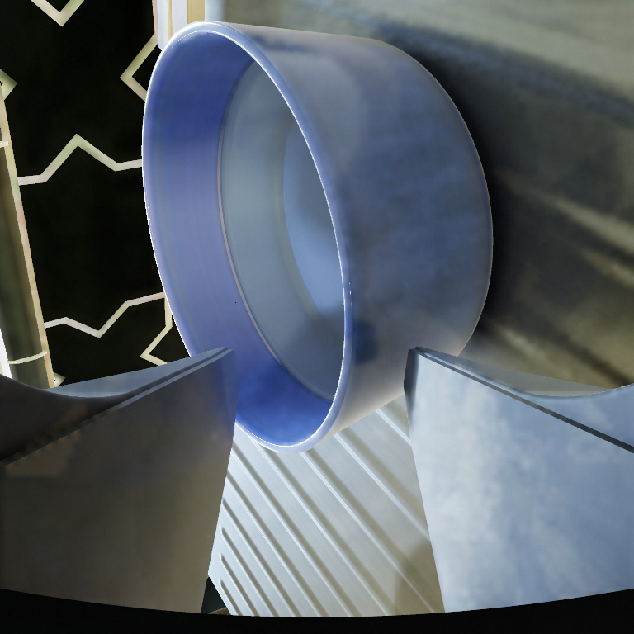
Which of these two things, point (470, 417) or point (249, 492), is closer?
point (470, 417)

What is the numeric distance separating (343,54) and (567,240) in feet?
0.205

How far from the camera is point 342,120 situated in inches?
4.74

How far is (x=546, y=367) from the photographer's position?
147 mm

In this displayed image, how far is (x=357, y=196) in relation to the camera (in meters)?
0.118

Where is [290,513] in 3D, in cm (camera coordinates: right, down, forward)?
(-1.2, 9.3, 29.5)

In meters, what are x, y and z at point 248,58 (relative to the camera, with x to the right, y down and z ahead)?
(-0.019, -0.070, 0.168)

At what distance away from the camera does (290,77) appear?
12.0 centimetres

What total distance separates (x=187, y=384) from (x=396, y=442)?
134mm

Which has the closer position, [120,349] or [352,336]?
[352,336]

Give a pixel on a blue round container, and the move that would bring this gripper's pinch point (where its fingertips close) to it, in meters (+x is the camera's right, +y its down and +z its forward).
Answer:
(295, 234), offset (-0.007, -0.033, 0.048)

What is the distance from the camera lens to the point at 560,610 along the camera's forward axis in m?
0.016

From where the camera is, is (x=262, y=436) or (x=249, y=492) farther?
(x=249, y=492)

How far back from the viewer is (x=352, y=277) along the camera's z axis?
0.117m

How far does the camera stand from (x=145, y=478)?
0.068m

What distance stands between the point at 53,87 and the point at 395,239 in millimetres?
303

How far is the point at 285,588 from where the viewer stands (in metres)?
0.327
